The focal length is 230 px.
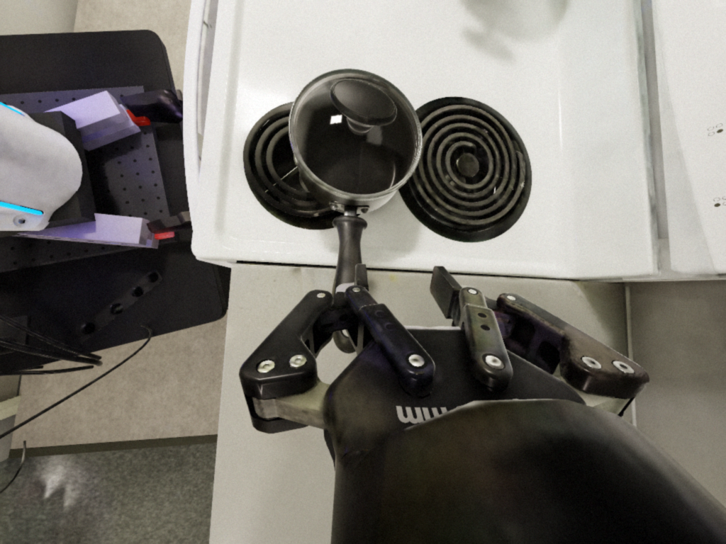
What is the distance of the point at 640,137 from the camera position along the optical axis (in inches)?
11.96

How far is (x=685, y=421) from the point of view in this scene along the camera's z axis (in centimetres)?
32.0

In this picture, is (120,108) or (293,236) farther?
(120,108)

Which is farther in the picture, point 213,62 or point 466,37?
point 466,37

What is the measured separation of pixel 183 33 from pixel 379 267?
1.788 meters

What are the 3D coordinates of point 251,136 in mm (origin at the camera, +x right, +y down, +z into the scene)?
(-147, -179, 305)

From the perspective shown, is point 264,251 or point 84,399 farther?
point 84,399

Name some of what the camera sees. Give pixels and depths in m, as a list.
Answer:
- glass lid (369, 132): 0.242 m
- white stove (193, 168): 0.352 m

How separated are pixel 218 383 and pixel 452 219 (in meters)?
1.280

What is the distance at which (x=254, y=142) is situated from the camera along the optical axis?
314mm

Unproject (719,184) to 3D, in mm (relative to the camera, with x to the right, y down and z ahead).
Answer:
(350, -86, 227)

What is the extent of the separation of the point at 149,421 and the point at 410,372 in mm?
1534

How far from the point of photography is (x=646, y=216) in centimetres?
29.4

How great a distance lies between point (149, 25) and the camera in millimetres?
1176

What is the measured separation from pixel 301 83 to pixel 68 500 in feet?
5.993

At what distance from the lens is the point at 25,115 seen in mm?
343

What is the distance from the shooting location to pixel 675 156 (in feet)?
0.842

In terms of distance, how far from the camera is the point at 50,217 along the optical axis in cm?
34.6
